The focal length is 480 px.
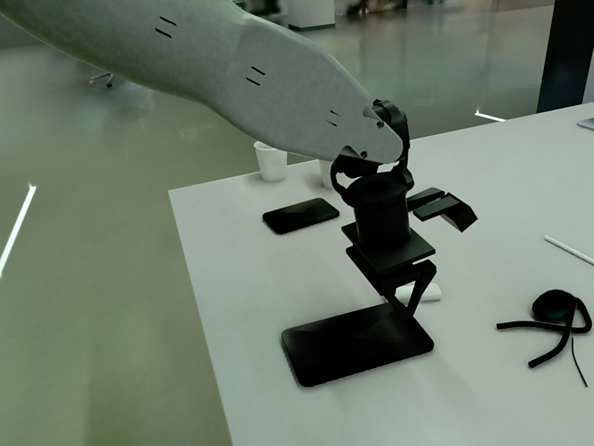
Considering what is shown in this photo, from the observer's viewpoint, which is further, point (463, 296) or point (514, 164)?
point (514, 164)

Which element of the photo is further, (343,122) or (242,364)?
(242,364)

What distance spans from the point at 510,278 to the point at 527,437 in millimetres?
269

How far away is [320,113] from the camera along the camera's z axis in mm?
407

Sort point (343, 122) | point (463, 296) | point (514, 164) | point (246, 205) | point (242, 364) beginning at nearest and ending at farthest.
point (343, 122) → point (242, 364) → point (463, 296) → point (246, 205) → point (514, 164)

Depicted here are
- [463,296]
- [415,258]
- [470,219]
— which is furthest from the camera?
[463,296]

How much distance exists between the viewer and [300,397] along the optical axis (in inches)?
21.09

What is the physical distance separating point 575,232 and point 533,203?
112 millimetres

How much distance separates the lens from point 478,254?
753 mm

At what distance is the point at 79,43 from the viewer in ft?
1.137

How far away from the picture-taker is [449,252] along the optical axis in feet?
2.502

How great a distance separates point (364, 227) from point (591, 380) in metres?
0.300

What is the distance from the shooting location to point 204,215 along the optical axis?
0.936 m

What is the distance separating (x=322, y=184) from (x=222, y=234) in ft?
0.858

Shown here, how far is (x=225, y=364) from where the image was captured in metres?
0.588

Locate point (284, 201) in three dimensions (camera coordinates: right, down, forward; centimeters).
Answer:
(-2.5, -4.3, 96.5)

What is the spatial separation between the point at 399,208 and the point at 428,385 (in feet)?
0.667

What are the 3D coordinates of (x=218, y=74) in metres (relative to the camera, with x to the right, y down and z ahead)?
(-0.061, -0.116, 0.376)

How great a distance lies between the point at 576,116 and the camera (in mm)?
1274

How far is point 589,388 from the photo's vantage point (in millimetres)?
518

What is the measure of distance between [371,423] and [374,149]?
11.04 inches

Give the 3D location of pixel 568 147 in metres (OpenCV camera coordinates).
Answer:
(0.614, -0.170, 1.096)

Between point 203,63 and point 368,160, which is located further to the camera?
point 368,160
